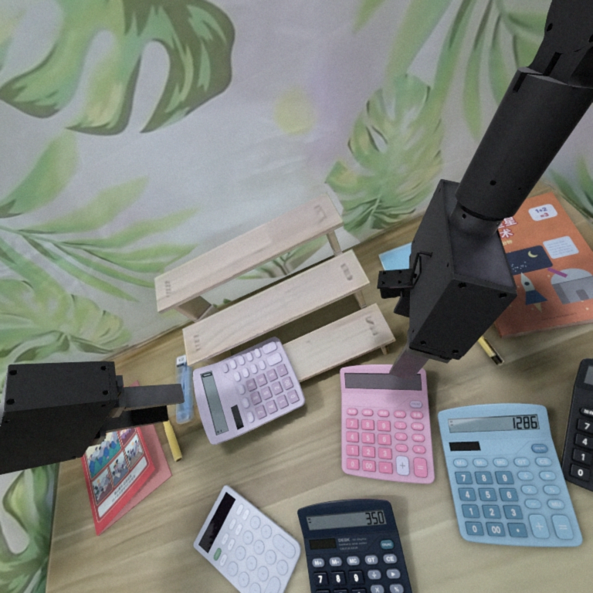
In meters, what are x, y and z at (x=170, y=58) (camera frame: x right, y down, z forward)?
(-0.118, -0.223, 0.296)

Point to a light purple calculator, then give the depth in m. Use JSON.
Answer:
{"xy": [258, 401], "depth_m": 0.460}

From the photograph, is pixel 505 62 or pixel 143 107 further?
pixel 505 62

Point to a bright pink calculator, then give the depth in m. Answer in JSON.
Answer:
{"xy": [367, 419], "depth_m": 0.441}

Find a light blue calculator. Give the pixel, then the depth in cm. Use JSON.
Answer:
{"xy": [506, 492], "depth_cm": 36.0}

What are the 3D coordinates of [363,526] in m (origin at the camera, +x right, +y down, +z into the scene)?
(0.080, 0.276, 0.379)

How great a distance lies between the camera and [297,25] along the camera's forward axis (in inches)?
12.00

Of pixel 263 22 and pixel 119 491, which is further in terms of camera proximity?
pixel 119 491

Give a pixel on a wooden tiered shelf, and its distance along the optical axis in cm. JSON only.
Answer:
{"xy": [300, 227], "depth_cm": 45.0}

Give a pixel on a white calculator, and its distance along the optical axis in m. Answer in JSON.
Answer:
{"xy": [252, 553], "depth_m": 0.424}

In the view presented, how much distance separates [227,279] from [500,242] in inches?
13.08

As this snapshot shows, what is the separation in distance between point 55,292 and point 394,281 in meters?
0.507

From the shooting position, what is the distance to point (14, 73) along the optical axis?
0.893ft

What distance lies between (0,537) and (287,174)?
0.734 metres

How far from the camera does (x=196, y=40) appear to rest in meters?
0.289

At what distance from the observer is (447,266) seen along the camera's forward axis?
0.229 meters

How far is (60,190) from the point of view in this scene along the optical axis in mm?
371

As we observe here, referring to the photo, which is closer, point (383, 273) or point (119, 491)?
point (383, 273)

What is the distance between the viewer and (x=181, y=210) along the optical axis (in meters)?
0.466

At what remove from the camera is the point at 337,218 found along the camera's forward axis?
1.429 feet

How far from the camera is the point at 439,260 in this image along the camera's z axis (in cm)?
25.1

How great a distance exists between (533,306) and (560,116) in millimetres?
342
